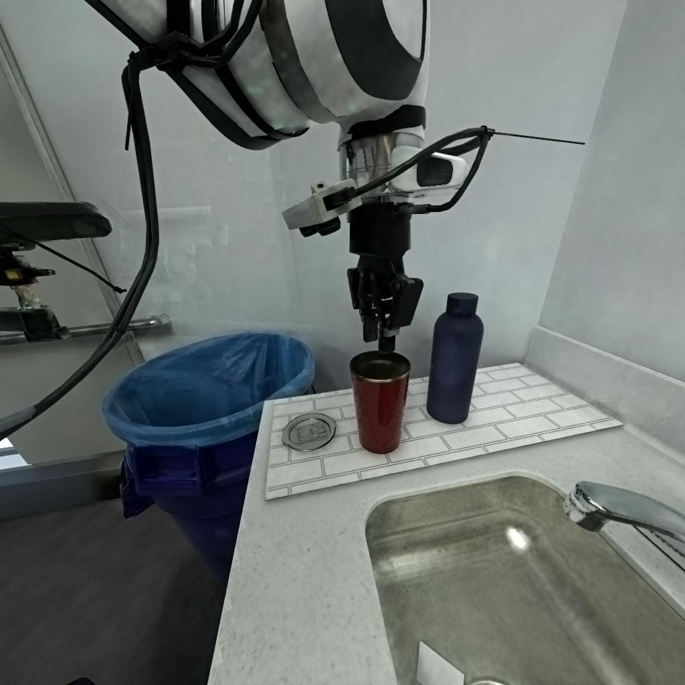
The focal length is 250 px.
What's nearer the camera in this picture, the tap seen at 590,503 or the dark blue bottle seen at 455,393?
the tap
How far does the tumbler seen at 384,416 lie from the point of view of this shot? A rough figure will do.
roughly 14 inches
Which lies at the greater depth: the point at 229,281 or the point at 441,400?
the point at 229,281
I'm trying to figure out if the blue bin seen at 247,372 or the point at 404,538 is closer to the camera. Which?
the point at 404,538
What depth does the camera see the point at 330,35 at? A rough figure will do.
roughly 6 inches
